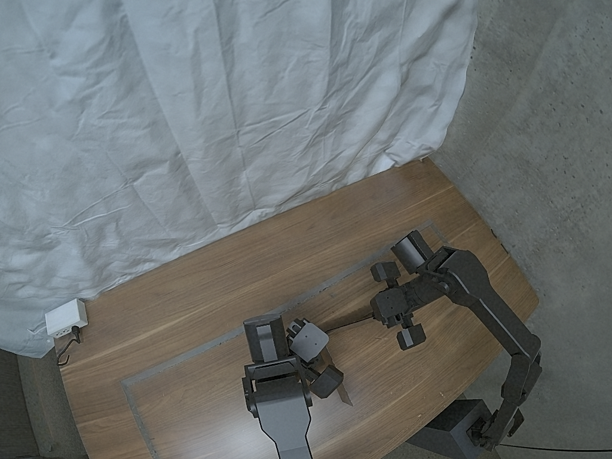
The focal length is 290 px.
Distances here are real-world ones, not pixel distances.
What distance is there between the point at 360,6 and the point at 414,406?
35.88 inches

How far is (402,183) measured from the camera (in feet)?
3.18

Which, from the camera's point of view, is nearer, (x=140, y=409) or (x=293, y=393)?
(x=293, y=393)

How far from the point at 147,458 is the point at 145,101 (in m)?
0.79

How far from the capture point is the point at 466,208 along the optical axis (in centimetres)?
94.1

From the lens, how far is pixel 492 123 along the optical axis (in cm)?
74.1

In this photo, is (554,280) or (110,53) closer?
(110,53)

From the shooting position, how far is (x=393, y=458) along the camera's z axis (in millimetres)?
1160

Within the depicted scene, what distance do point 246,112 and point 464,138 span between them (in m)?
0.77

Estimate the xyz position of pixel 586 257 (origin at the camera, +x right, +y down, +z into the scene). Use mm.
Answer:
(846, 86, 562)

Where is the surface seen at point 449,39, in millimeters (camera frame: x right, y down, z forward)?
(388, -514, 584)

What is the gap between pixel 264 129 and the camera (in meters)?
0.57

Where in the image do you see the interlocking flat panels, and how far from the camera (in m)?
(357,322), 0.587 m

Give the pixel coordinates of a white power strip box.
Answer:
(57, 319)

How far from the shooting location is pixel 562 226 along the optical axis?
0.63 m

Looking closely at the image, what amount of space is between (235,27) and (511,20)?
75.6cm

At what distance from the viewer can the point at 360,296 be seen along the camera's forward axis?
0.75 meters

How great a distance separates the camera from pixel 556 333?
71.5 cm

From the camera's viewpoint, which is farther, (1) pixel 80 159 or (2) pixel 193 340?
(2) pixel 193 340
